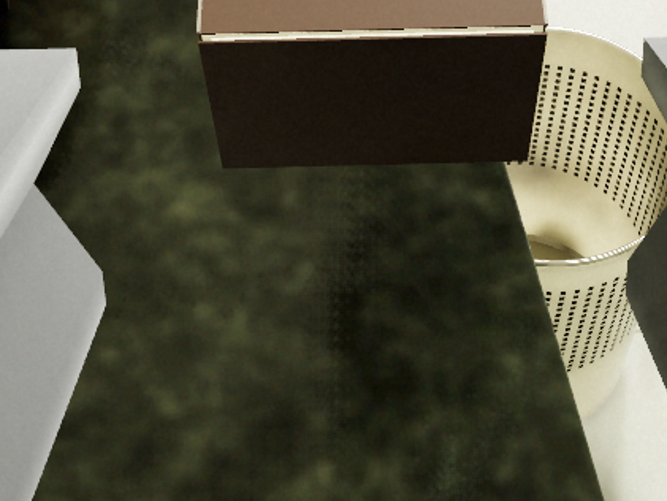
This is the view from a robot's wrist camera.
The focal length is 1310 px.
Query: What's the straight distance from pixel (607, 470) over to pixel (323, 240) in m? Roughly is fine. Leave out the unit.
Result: 0.83
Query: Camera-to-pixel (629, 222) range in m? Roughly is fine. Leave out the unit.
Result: 1.09
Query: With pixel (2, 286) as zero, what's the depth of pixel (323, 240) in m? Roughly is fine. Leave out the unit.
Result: 0.24
